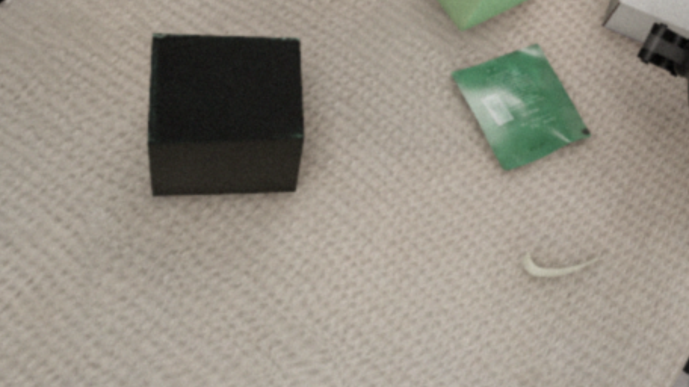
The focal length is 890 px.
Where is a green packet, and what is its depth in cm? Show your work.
Location: (505, 103)
Edges: (495, 57), (548, 154)
Span in the image = sqrt((548 - 495)^2 + (154 - 57)^2) = 111 px
Real span: about 9.5 cm
Distance = focal length * real span / span in the image = 890 * 9.5 / 111 = 76.2 cm
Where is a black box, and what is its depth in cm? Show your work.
Location: (207, 114)
Edges: (148, 114), (303, 114)
Span in the image = 303 - 148 = 155 px
Real span: about 10.1 cm
Distance = focal length * real span / span in the image = 890 * 10.1 / 155 = 58.0 cm
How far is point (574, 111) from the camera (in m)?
0.747
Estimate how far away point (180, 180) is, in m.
0.635
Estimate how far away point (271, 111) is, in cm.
59.6
